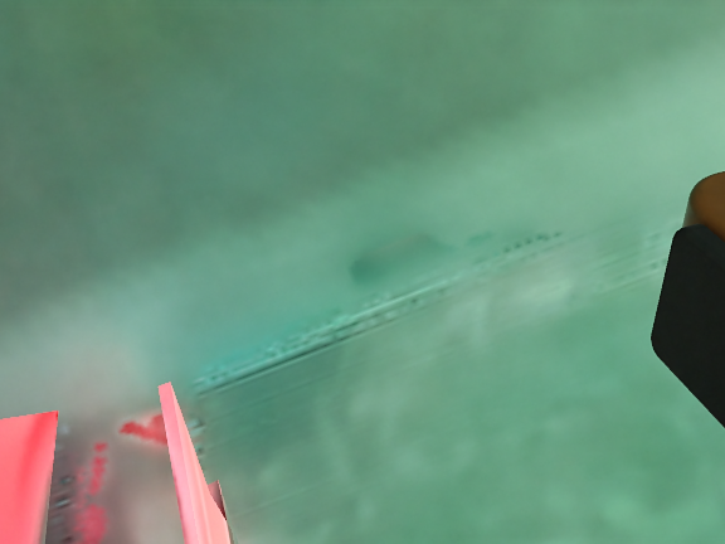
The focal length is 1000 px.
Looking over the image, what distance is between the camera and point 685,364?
0.134 meters

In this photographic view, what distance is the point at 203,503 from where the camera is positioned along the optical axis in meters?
0.578

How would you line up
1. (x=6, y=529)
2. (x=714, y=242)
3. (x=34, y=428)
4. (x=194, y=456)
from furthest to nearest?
(x=194, y=456), (x=34, y=428), (x=6, y=529), (x=714, y=242)

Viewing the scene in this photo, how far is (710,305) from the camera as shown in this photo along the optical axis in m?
0.126

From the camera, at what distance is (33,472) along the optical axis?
39.5 cm

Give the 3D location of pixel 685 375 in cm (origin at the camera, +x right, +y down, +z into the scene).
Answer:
(4.3, 1.4, 13.5)

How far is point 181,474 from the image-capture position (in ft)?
1.846

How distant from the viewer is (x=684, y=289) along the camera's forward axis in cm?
13.0

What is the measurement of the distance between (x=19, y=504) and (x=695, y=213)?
0.318 meters

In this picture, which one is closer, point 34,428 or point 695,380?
point 695,380

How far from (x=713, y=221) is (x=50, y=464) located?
13.43 inches

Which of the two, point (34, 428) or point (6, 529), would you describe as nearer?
point (6, 529)

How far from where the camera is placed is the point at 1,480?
373 mm

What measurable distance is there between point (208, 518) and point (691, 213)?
1.608 feet

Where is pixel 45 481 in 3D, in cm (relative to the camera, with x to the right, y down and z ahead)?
(-12.8, 8.4, 40.1)

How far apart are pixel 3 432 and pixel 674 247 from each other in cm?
31.8

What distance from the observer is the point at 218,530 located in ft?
1.947

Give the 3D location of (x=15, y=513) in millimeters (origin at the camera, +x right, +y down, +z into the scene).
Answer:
(-130, 91, 374)

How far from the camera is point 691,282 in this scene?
12.8cm

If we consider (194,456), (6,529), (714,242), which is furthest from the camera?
(194,456)

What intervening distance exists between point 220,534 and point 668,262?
0.507 metres

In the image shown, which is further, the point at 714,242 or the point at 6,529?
the point at 6,529
